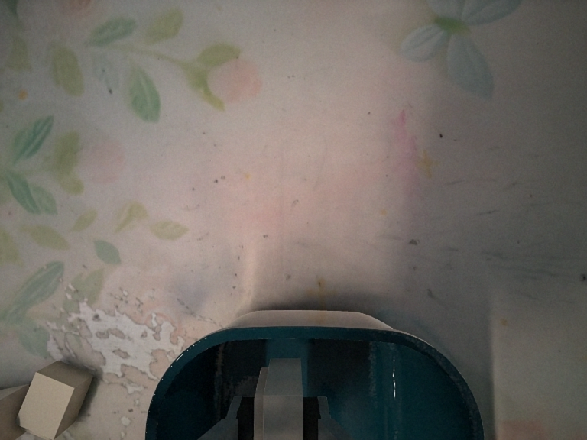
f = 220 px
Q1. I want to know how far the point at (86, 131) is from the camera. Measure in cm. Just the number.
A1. 18.9

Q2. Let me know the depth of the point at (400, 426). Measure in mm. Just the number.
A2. 163

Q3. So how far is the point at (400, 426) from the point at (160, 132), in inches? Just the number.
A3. 11.7

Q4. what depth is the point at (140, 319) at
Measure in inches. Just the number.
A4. 7.0

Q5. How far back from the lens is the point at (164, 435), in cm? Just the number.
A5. 11.6

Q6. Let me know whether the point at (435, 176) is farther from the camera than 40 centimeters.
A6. no

